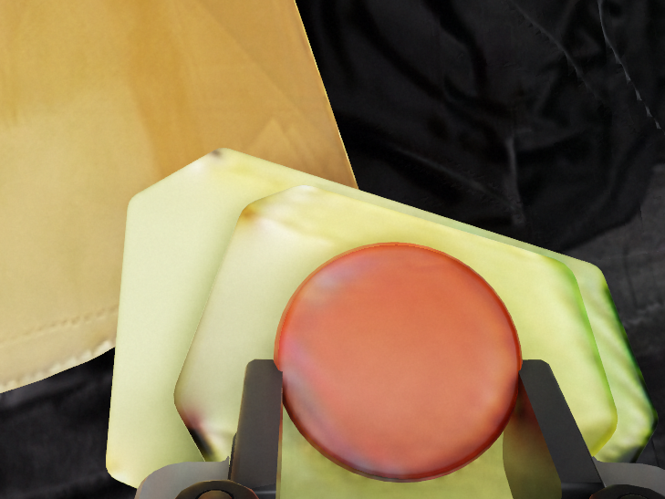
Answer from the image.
How far would I have to move to get from the spot at pixel 594,210 to the spot at pixel 569,185 in a straight line?
a) 4.4 centimetres
b) 0.9 centimetres
c) 9.4 centimetres
d) 2.0 centimetres
a)
camera to the spot at pixel 594,210 distance pls
a) 65.3 centimetres
b) 118.9 centimetres
b)
Tell me the distance from the viewpoint to the spot at pixel 420,304.
a) 9.7 centimetres
b) 6.1 centimetres
c) 3.9 centimetres
d) 15.4 centimetres
d)
In this picture, how far from the camera is the spot at pixel 401,246?
a) 15.5 centimetres
b) 43.1 centimetres
c) 25.9 centimetres
d) 71.7 centimetres
a)
How do the spot at pixel 338,330 and the spot at pixel 24,424 compare, which is closer to the camera?
a) the spot at pixel 24,424
b) the spot at pixel 338,330
b)
If I'm looking through this camera, how far away is the spot at pixel 451,163?
a) 119.4 centimetres
b) 75.2 centimetres
a)
